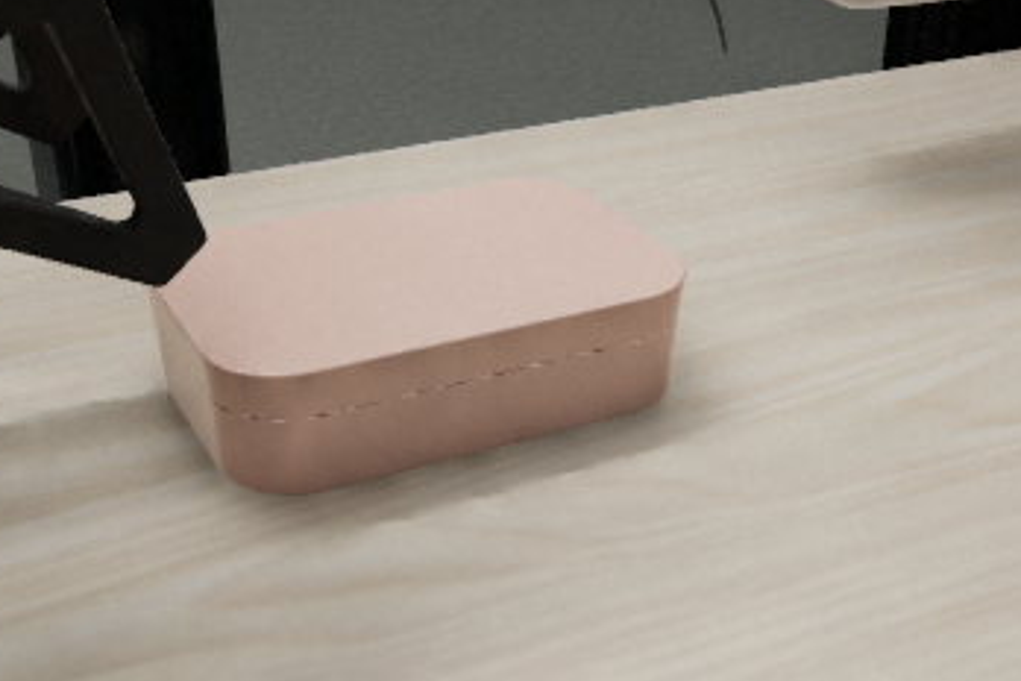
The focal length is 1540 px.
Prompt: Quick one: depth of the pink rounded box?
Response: ~343mm.

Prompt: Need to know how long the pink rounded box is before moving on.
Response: ~129mm.

